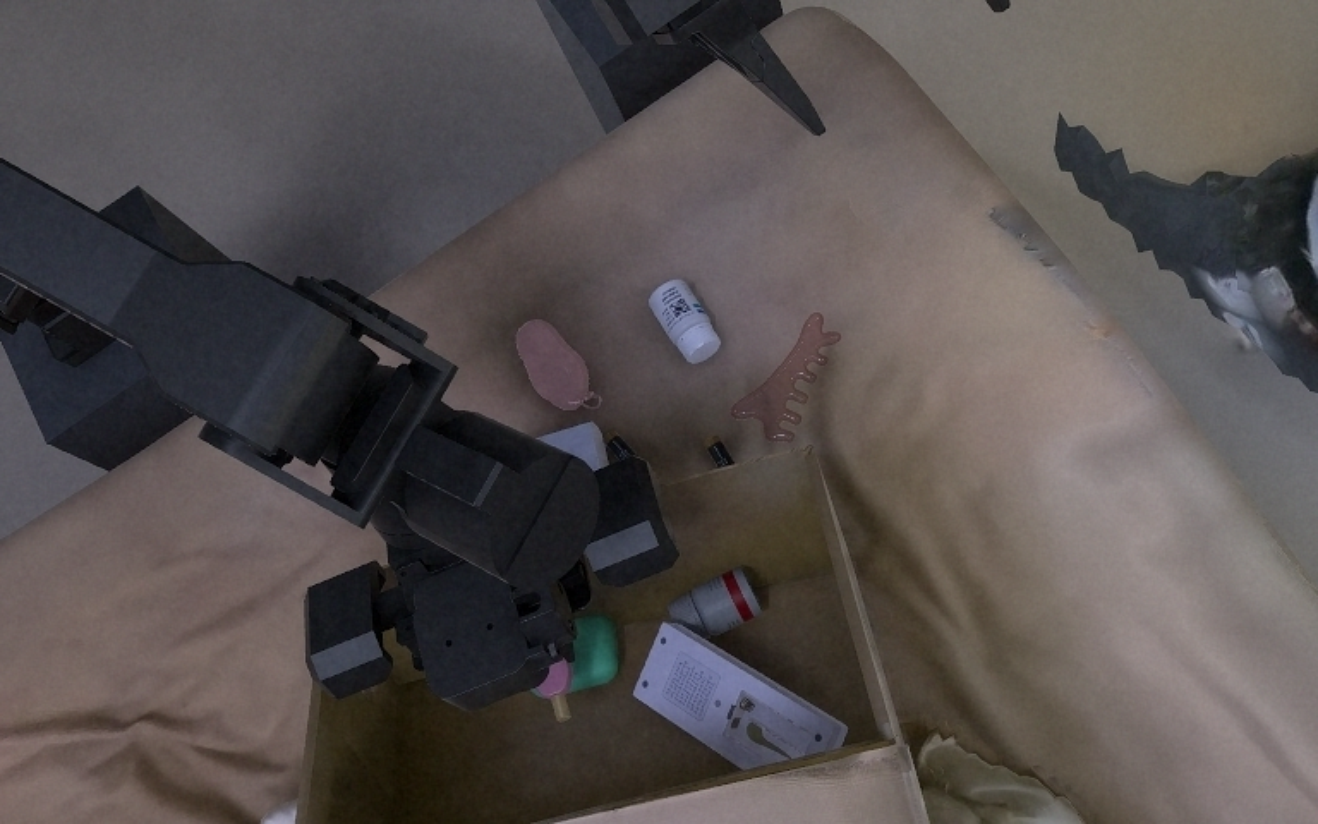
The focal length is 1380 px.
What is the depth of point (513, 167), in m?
1.460
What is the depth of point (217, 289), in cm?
53.7
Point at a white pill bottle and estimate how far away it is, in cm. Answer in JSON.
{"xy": [668, 304], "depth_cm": 84.9}
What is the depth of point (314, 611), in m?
0.680
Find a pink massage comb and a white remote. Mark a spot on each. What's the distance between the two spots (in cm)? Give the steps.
Pink massage comb: pixel (754, 404), depth ≈ 83.5 cm
White remote: pixel (689, 675), depth ≈ 74.3 cm
Gap in the image plane ≈ 15.2 cm
Depth gap = 83.5 - 74.3 = 9.2 cm
Straight-line distance = √(gap in the image plane² + depth gap²) = √(15.2² + 9.2²) = 17.8 cm
